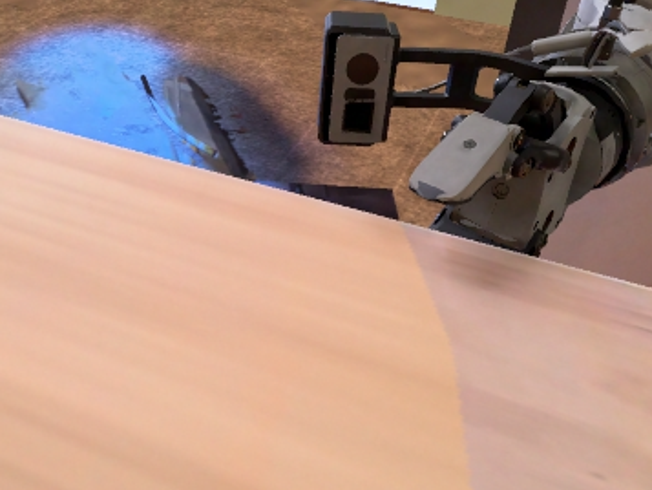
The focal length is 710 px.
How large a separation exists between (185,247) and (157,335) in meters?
0.047

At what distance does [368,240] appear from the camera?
0.924ft

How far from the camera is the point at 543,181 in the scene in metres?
0.315

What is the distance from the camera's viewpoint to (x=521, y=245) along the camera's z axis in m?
0.335

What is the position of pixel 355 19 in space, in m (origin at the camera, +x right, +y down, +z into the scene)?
(0.015, -0.116, 0.366)

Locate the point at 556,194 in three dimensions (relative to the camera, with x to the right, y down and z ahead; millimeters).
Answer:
(106, -24, 341)

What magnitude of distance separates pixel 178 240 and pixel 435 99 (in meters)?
0.190

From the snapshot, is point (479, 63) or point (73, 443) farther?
point (479, 63)

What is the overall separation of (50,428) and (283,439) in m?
0.067

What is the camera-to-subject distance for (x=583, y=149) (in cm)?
34.5

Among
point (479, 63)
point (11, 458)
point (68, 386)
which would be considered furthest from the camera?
point (479, 63)

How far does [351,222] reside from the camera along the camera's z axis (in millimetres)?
291

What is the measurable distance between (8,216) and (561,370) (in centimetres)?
21.1

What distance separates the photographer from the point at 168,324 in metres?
0.236

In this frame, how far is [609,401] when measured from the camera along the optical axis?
227 millimetres

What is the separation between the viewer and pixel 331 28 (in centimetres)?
35.7

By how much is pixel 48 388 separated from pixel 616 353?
0.181 metres

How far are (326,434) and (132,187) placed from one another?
0.480 feet

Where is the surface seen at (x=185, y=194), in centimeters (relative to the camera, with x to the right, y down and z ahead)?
(-6.0, -2.1, 29.7)

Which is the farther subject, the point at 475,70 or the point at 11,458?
the point at 475,70

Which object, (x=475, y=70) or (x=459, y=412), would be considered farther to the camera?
(x=475, y=70)

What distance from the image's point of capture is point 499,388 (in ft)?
0.744

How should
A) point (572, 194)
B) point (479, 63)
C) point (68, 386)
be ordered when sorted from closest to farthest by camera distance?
point (68, 386)
point (572, 194)
point (479, 63)
